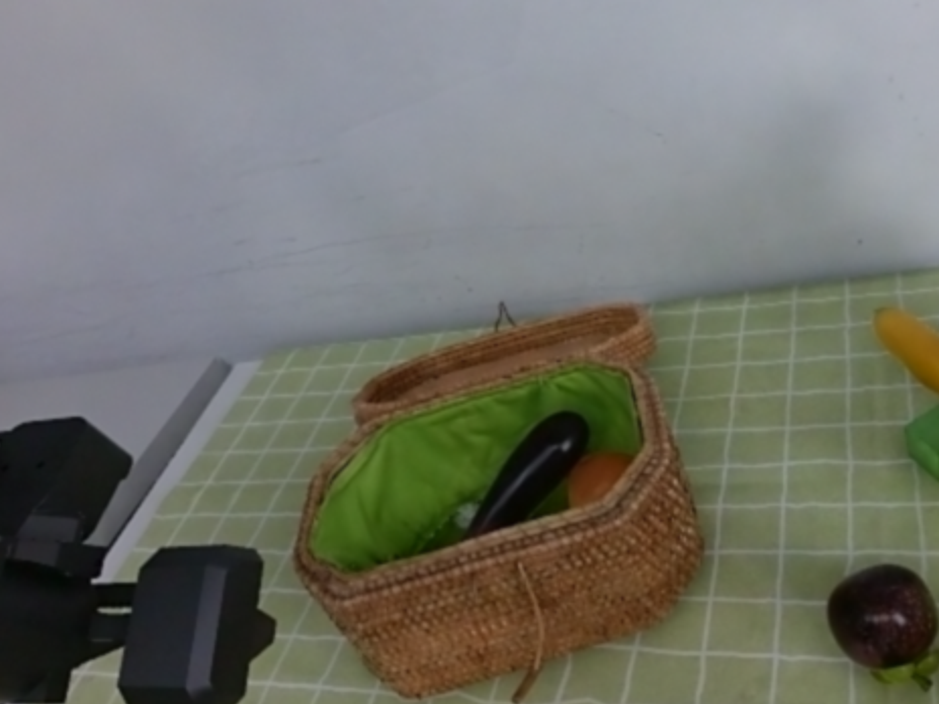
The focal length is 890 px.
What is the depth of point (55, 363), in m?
1.152
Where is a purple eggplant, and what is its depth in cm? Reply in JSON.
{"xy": [519, 478], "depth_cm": 65.9}
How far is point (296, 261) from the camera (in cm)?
96.9
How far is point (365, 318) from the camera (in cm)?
100.6
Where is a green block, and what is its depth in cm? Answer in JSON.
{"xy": [937, 425], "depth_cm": 63.6}
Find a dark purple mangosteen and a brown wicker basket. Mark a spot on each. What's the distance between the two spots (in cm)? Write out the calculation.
Dark purple mangosteen: at (891, 605), depth: about 51.1 cm
Brown wicker basket: at (401, 626), depth: about 57.6 cm
Difference across the image: about 29.7 cm
Depth difference = 57.6 - 51.1 = 6.5 cm
Total distance = sqrt(difference across the image^2 + depth difference^2) = sqrt(29.7^2 + 6.5^2) = 30.4 cm
